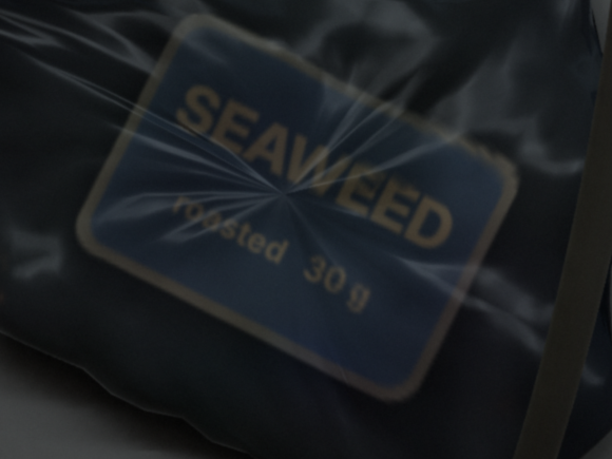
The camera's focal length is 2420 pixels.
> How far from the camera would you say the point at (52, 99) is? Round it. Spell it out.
forty centimetres
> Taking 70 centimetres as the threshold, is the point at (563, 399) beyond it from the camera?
no
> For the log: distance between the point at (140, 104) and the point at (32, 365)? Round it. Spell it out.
five centimetres
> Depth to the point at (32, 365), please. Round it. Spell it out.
forty-one centimetres
